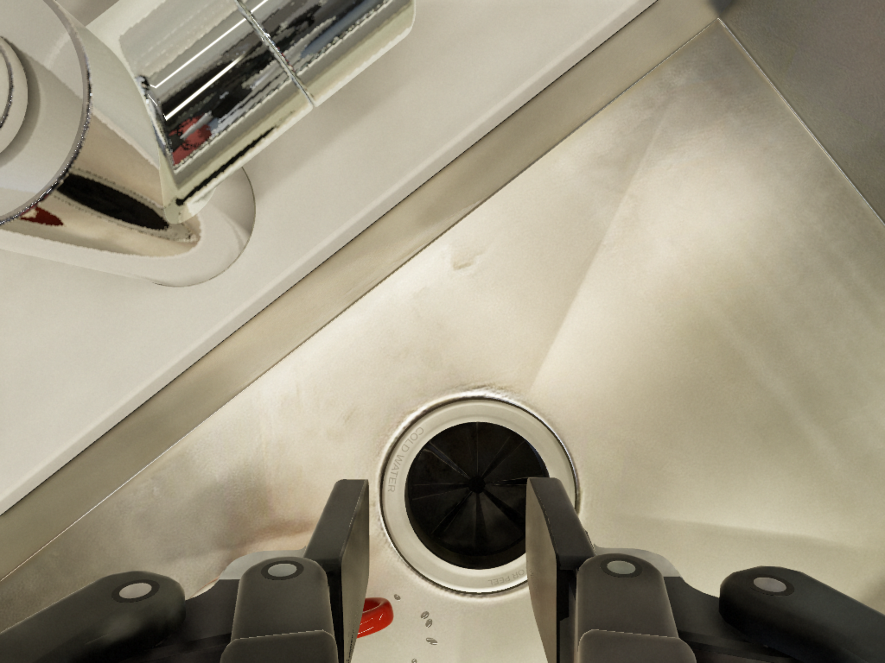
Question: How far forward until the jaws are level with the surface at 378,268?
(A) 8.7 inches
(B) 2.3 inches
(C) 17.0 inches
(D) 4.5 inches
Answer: A

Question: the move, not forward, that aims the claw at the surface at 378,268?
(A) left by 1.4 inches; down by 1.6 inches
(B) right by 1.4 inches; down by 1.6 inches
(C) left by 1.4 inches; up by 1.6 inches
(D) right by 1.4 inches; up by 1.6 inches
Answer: C

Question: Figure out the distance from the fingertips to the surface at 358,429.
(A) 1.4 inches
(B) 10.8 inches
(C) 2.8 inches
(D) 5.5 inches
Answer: B

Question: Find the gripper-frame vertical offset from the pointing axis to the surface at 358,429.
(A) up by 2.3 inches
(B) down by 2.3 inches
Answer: B

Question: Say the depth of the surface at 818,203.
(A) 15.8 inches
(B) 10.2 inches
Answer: A

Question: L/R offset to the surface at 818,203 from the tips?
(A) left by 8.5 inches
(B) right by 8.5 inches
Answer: B

